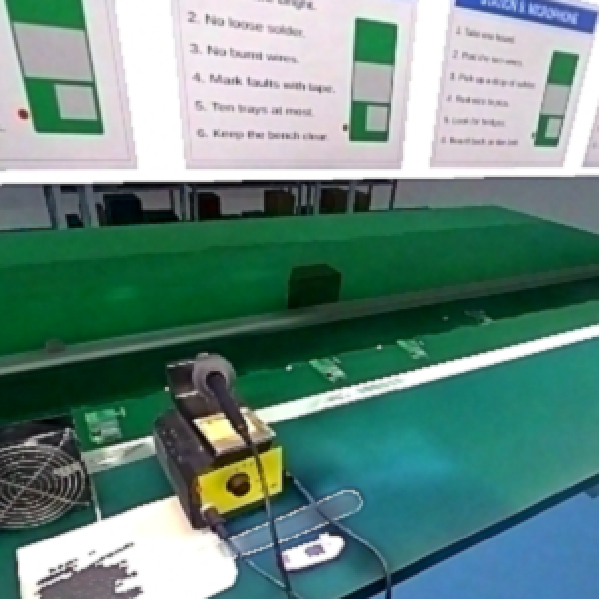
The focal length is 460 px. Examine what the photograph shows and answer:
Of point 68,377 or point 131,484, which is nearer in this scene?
point 131,484

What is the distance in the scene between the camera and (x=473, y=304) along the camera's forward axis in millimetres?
1322

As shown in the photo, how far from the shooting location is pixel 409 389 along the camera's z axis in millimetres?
834

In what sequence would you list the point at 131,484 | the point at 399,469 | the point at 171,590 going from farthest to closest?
the point at 399,469 → the point at 131,484 → the point at 171,590

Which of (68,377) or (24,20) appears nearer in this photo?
(24,20)

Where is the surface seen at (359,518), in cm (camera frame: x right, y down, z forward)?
(7.8, 28.5, 53.6)

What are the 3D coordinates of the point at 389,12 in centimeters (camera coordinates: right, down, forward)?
(10.4, -31.2, 61.0)

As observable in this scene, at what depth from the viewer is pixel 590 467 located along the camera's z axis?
0.657 meters

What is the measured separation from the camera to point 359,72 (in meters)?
0.608

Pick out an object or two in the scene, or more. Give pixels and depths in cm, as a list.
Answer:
- soldering station (215, 486): 49.4 cm
- white sheet (74, 596): 41.4 cm
- black fan (20, 475): 47.9 cm

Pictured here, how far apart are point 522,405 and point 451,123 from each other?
1.592 ft

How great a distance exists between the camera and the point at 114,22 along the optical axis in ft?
1.569

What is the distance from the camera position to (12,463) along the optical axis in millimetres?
463

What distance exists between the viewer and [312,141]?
59.8cm

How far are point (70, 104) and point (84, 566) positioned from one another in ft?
1.523

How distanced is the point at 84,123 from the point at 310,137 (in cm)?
24.7

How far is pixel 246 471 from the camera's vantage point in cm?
51.3

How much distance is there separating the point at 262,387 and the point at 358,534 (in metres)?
0.383
